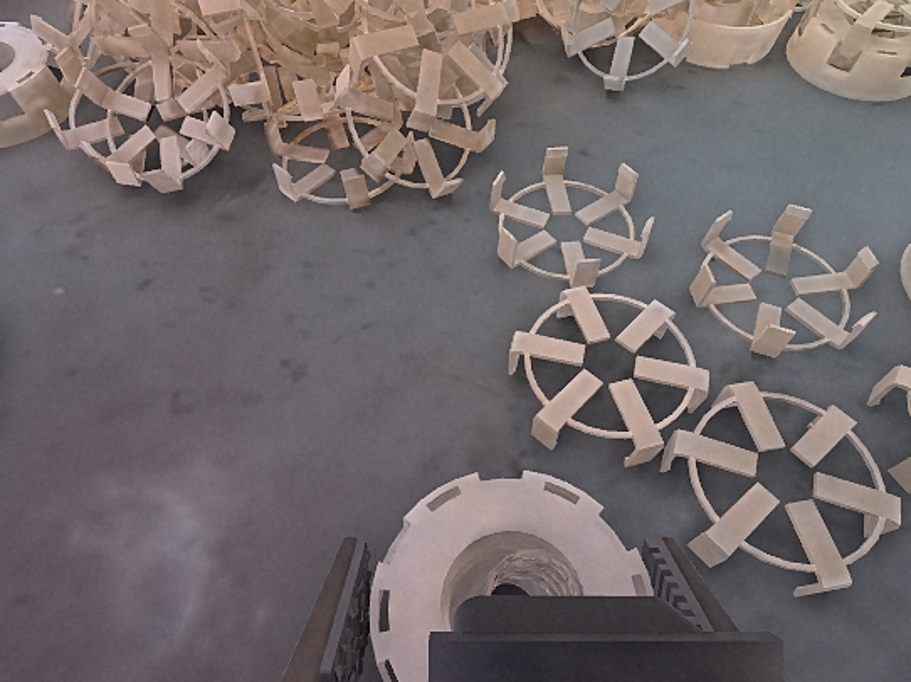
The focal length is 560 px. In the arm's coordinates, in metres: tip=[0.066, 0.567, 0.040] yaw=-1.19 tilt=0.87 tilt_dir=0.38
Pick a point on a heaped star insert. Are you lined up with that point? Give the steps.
Heaped star insert: pixel (143, 141)
Going straight down, the gripper lands at: (500, 598)
Offset right in the image ≈ -0.142 m
Offset up in the image ≈ 0.178 m
Image right, in the arm's axes = (cos(yaw), sin(yaw)) = (cos(-1.19), sin(-1.19)) = (0.372, -0.928)
Image up, in the arm's axes = (-sin(yaw), cos(yaw)) = (0.928, 0.372)
Move = offset right × image right + offset up × image up = -0.142 × (0.372, -0.928) + 0.178 × (0.928, 0.372) = (0.112, 0.198) m
New position = tip + move = (0.066, 0.567) + (0.112, 0.198) = (0.178, 0.765) m
Length of the move = √(0.112² + 0.198²) = 0.227 m
Lined up (within 0.02 m)? 0.227 ≥ 0.02, so no
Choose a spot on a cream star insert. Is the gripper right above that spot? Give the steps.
Cream star insert: pixel (523, 341)
Going straight down, the gripper lands at: (500, 598)
Offset right in the image ≈ 0.010 m
Offset up in the image ≈ 0.078 m
Image right, in the arm's axes = (cos(yaw), sin(yaw)) = (cos(-1.19), sin(-1.19)) = (0.372, -0.928)
Image up, in the arm's axes = (-sin(yaw), cos(yaw)) = (0.928, 0.372)
Move = offset right × image right + offset up × image up = 0.010 × (0.372, -0.928) + 0.078 × (0.928, 0.372) = (0.076, 0.020) m
New position = tip + move = (0.066, 0.567) + (0.076, 0.020) = (0.142, 0.587) m
Length of the move = √(0.076² + 0.020²) = 0.079 m
Lined up (within 0.02 m)? 0.079 ≥ 0.02, so no
